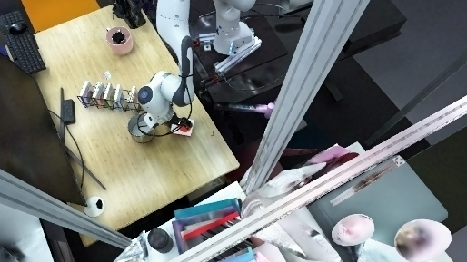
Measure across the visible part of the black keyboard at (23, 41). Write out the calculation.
True span ≈ 12.4 cm
Edges: (9, 48), (32, 38)
Apparent span = √((32 - 9)² + (48 - 38)²) = 25 px
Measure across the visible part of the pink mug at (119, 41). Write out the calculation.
True span ≈ 15.0 cm
Edges: (119, 26), (119, 54)
Apparent span = 54 - 26 = 28 px
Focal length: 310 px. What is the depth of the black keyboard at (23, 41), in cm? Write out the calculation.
Depth = focal length · true span / apparent span = 310 · 12.4 / 25 = 153.8 cm
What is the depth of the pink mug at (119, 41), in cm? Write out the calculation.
Depth = focal length · true span / apparent span = 310 · 15.0 / 28 = 166.1 cm
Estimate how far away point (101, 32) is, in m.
1.691
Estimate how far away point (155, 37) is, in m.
1.679
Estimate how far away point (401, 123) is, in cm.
234.9
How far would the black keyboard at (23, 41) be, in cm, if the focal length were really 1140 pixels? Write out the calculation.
Depth = focal length · true span / apparent span = 1140 · 12.4 / 25 = 565.4 cm
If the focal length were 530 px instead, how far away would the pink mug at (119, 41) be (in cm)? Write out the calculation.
Depth = focal length · true span / apparent span = 530 · 15.0 / 28 = 283.9 cm
